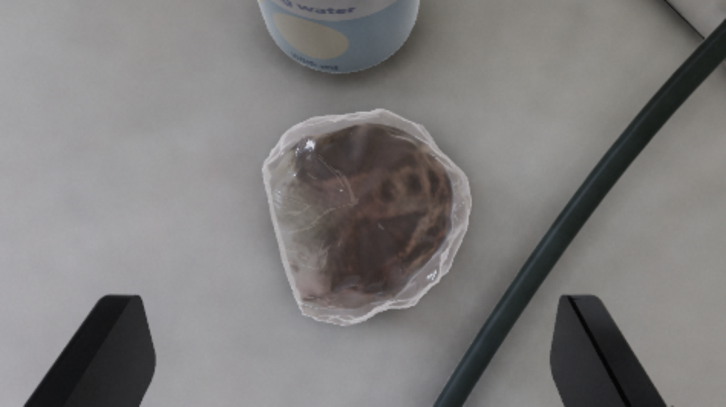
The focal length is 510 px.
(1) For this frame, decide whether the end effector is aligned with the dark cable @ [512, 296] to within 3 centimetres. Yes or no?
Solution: No
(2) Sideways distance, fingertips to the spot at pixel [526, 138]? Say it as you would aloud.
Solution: Seven centimetres right
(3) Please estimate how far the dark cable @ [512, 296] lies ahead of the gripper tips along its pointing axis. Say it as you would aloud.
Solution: Four centimetres
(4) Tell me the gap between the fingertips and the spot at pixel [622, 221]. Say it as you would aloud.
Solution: Thirteen centimetres
